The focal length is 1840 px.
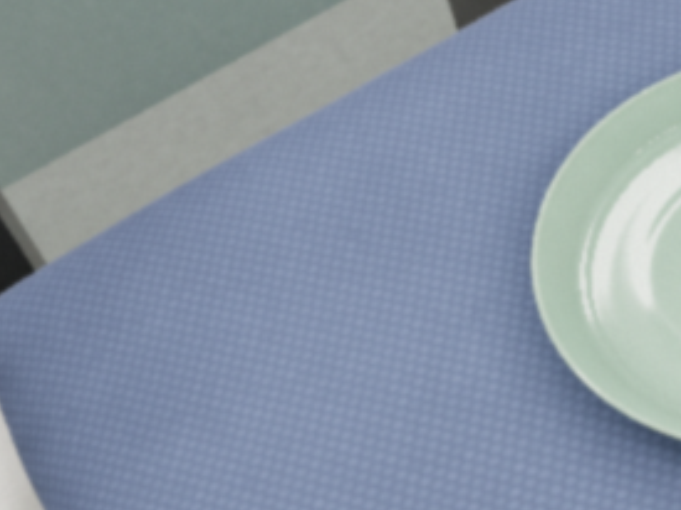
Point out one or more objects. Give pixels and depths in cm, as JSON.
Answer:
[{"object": "green plate", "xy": [677, 293], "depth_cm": 73.7}]

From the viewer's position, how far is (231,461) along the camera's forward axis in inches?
29.62

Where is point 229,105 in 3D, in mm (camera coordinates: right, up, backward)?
(-121, 163, -2009)

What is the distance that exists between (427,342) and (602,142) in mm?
114

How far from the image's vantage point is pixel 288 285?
2.628 feet

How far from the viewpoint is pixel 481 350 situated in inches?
29.62

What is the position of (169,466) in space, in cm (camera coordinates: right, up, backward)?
(-7.0, -8.6, -75.9)

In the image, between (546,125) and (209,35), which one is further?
(209,35)

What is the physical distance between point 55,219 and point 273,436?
1.25 m

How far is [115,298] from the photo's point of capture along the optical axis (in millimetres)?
823

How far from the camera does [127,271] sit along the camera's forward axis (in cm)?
83.0

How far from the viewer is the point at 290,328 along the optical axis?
78.7cm

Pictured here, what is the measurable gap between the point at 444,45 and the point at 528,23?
0.04 metres

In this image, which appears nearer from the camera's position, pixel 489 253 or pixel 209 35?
pixel 489 253

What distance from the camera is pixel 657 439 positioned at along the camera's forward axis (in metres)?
0.70

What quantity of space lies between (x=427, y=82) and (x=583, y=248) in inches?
5.35

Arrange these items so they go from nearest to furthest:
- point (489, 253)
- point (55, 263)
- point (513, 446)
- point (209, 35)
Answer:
1. point (513, 446)
2. point (489, 253)
3. point (55, 263)
4. point (209, 35)

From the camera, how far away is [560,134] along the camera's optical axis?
81.1cm
